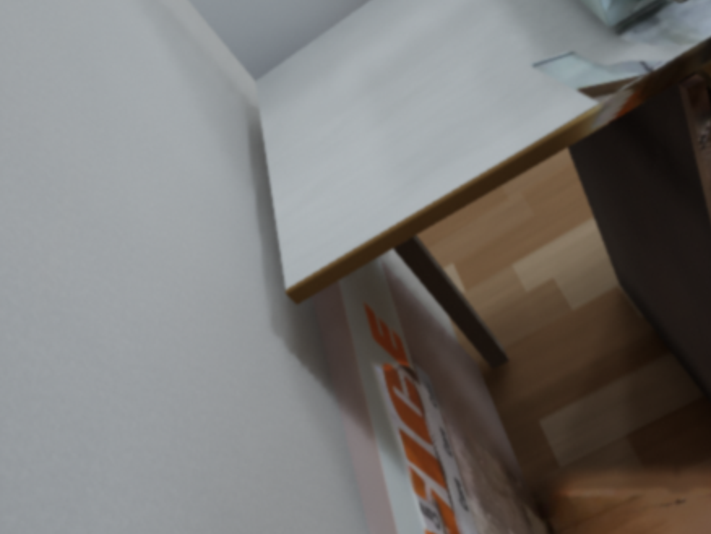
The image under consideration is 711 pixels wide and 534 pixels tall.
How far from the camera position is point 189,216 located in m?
0.642

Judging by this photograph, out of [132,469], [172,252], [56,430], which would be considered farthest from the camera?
[172,252]

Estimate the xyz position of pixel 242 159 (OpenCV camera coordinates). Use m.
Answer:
(-0.142, -0.135, 0.874)

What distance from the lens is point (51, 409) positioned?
364 mm

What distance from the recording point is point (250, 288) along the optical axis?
0.678 meters

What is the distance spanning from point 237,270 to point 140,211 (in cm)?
13.3

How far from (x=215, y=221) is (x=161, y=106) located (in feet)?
0.475

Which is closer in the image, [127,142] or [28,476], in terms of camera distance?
[28,476]

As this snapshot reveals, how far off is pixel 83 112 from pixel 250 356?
0.800ft

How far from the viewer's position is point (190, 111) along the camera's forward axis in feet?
2.630

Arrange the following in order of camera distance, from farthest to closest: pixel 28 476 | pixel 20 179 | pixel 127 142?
pixel 127 142 → pixel 20 179 → pixel 28 476

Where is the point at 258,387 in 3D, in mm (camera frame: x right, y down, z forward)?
(-81, 101, 581)

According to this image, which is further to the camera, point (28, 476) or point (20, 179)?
point (20, 179)

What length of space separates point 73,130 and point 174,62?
33.4 cm

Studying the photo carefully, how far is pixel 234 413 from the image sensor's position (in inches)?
20.62

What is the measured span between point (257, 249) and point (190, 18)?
0.455m

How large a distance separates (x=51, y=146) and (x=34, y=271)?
0.424 feet

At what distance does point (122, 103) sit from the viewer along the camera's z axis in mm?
649

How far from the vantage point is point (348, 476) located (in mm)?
640

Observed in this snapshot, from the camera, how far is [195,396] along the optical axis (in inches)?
19.27

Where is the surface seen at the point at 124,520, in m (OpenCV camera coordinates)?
(-0.122, 0.133, 0.367)

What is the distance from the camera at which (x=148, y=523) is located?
0.381 meters

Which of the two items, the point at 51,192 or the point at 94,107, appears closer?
the point at 51,192
